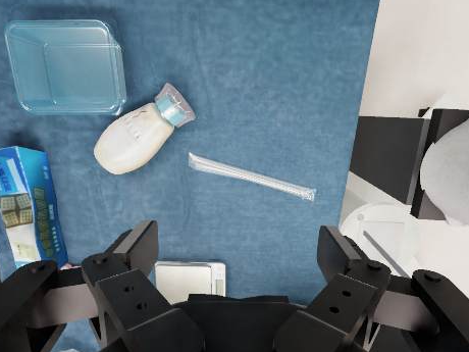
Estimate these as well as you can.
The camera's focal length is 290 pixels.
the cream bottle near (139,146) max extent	11.5 cm.
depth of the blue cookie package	43.6 cm.
